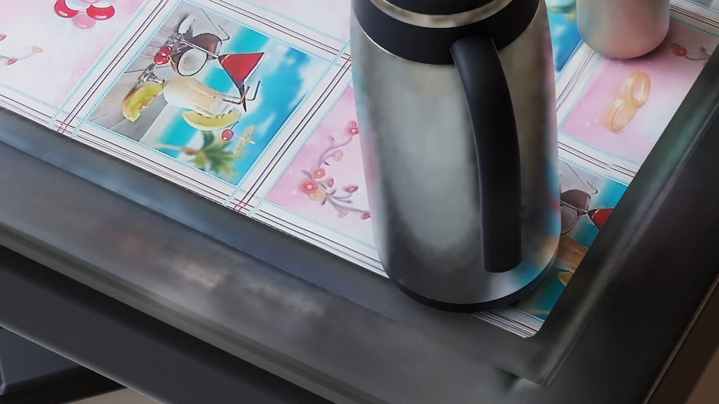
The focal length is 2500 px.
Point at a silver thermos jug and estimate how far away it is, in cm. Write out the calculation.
Location: (475, 249)
Opposite edges: (358, 132), (556, 115)
Size in pixels = sqrt((556 - 358)^2 + (132 - 115)^2) = 199 px
Actual size: about 12.4 cm
Distance from the camera = focal length * actual size / size in pixels = 2500 * 12.4 / 199 = 155.8 cm
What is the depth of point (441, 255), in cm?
160.6
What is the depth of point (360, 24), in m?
1.482
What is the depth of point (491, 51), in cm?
144.4
